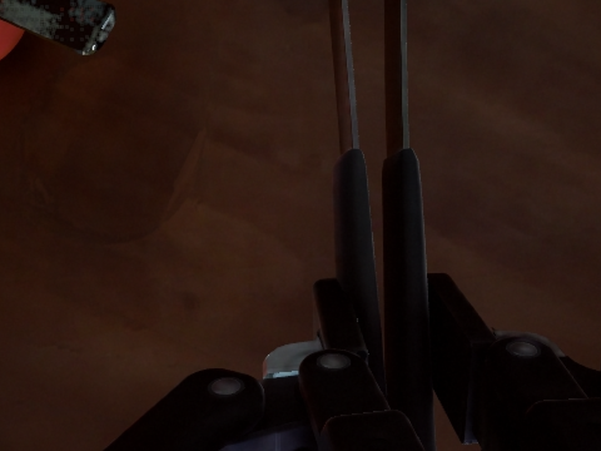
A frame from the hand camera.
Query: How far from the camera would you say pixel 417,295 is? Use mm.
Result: 157 mm
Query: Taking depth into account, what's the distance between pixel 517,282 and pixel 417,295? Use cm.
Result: 15 cm
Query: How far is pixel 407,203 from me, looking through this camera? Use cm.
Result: 16 cm
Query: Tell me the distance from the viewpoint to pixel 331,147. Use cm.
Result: 28 cm
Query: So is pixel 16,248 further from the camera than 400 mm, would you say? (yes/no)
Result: no
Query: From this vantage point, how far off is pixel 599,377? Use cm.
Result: 13 cm
